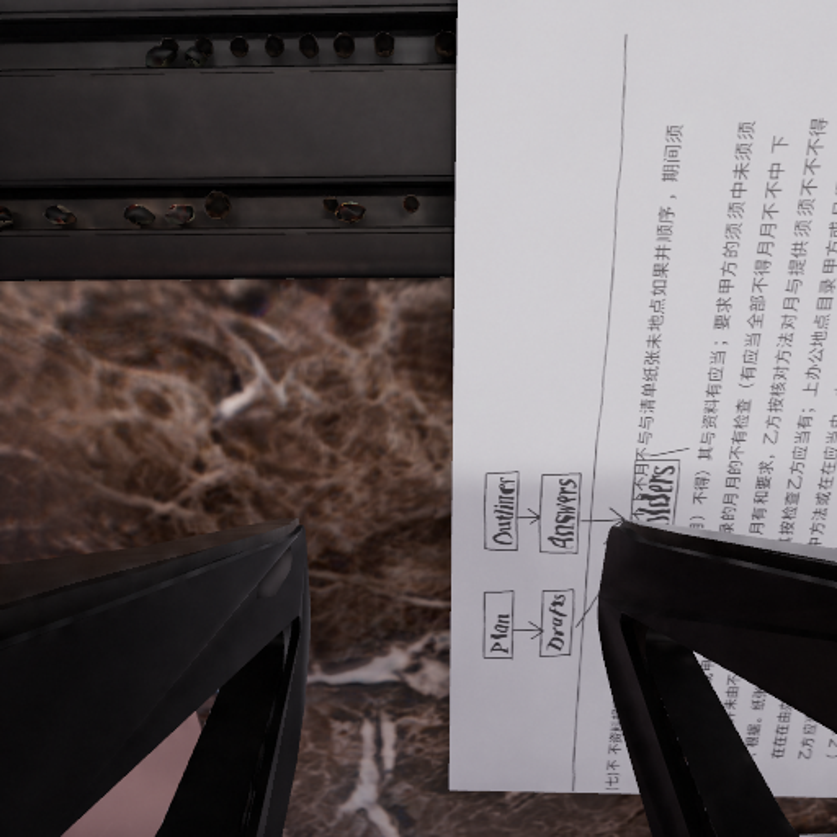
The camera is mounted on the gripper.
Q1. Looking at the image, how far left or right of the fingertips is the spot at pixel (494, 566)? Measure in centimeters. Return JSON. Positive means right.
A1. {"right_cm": 1.2}

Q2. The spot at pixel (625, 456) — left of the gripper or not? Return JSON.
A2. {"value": false}

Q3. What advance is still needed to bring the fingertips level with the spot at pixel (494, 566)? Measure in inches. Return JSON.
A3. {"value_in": 2.3}

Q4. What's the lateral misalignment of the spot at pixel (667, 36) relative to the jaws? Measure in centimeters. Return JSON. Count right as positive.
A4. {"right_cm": 4.1}

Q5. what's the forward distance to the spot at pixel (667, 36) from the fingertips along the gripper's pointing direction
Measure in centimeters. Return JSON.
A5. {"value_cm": 5.7}

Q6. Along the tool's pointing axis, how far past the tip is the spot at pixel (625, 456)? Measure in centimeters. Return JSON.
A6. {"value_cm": 5.8}

